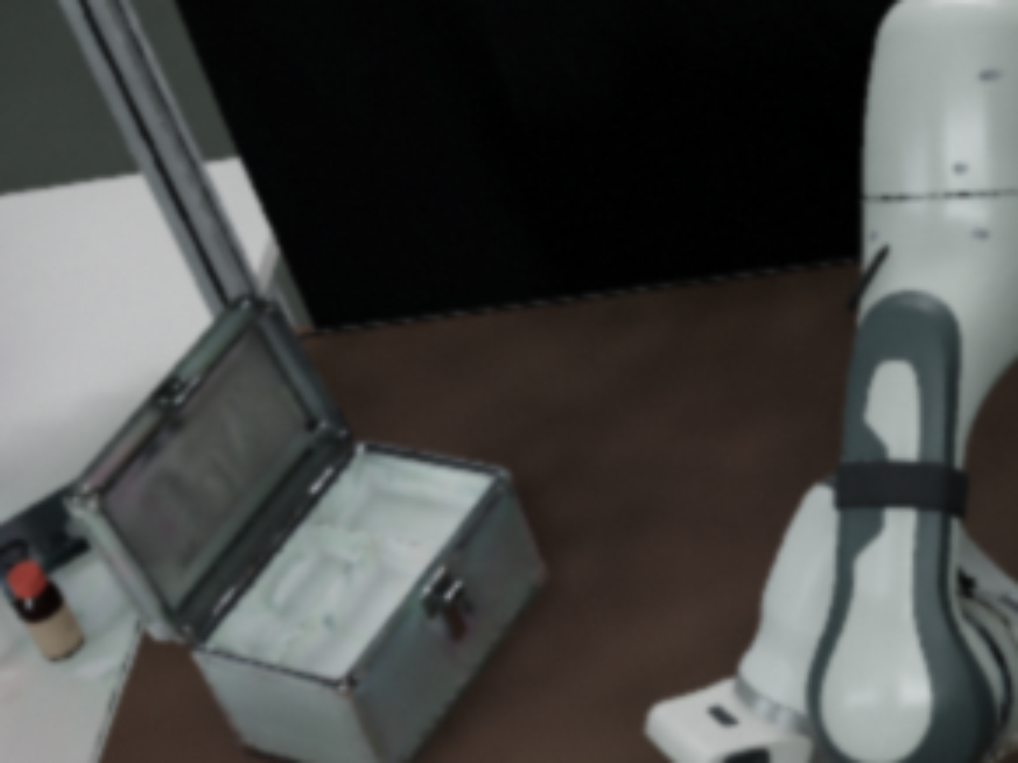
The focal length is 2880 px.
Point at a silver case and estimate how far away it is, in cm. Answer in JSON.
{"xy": [236, 470], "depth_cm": 228.8}
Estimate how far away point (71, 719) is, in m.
2.40
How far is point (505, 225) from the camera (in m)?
2.54
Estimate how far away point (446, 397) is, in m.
2.54
